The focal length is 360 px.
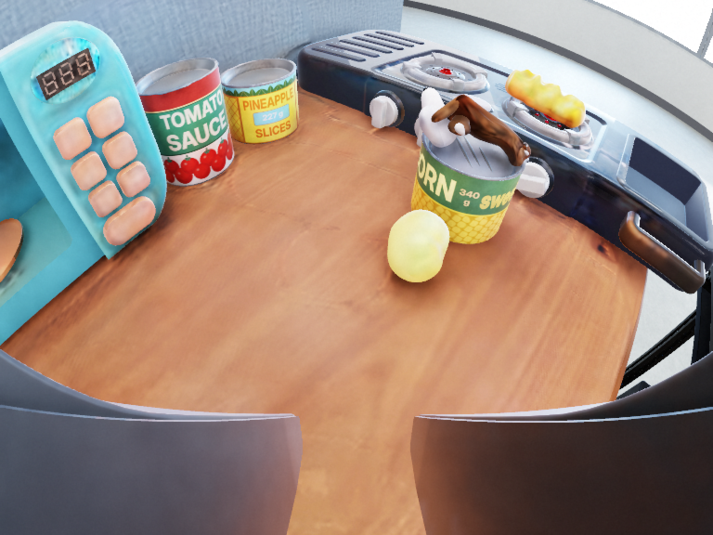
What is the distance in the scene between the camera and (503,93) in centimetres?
30.3

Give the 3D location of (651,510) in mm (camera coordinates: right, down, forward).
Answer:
(16, 13, 12)

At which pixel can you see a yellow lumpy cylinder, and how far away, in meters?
[554,101], 0.251 meters

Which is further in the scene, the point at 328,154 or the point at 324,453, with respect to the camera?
the point at 328,154

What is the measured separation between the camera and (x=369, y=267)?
213 millimetres

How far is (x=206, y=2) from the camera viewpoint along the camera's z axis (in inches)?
9.81

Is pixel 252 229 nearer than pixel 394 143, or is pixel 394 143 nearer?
pixel 252 229

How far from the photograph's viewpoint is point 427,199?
8.59 inches

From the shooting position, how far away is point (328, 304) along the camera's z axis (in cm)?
19.6

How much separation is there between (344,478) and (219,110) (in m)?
0.250

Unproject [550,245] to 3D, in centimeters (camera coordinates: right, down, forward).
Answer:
(13.9, -1.6, 23.2)

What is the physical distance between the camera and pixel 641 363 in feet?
1.315

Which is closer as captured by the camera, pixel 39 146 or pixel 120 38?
pixel 39 146

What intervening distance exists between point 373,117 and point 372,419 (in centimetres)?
25.4

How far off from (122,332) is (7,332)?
0.331 feet

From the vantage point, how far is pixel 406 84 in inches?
11.37

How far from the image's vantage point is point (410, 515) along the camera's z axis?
129 mm

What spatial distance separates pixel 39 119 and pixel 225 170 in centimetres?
16.1
